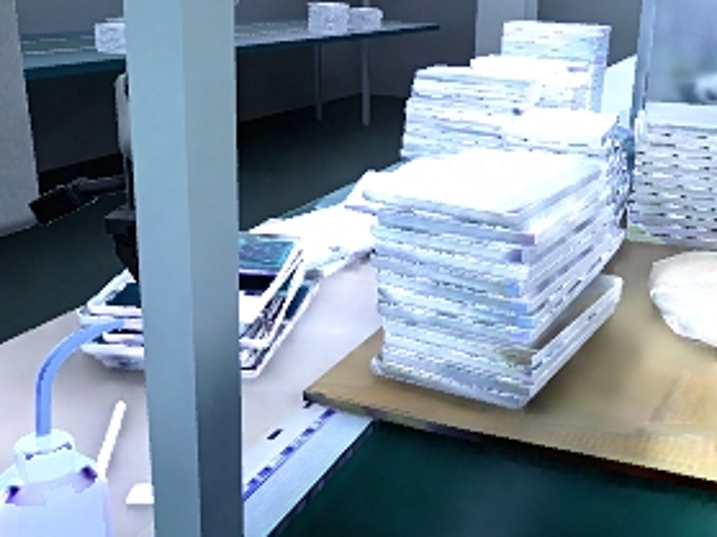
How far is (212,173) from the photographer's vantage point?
45.2cm

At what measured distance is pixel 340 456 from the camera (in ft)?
2.27

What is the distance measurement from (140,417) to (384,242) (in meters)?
0.26

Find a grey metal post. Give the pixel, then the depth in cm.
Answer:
(181,211), 44.2 cm

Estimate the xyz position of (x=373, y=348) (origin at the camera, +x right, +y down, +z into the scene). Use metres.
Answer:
(0.017, 0.081, 0.863)

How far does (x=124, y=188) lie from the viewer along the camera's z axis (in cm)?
76.0

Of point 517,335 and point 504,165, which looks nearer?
point 517,335

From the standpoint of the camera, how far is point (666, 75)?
200.0 centimetres

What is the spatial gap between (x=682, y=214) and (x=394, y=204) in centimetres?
60.8

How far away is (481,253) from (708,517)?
0.908ft

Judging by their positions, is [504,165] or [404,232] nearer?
[404,232]

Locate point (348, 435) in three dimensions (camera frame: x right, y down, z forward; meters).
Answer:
(-0.008, 0.142, 0.722)

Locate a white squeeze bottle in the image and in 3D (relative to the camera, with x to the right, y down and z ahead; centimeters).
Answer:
[29, 520], at (-17.0, 13.1, 46.0)

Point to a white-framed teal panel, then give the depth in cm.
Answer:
[265, 263], 93.3 cm

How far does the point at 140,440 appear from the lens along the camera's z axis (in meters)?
0.72

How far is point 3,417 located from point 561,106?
142.5 cm

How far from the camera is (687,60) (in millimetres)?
1969

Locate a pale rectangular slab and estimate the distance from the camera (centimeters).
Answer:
(579, 307), 81.4 centimeters

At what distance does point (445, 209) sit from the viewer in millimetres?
732

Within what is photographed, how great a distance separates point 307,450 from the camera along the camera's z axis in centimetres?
70.0
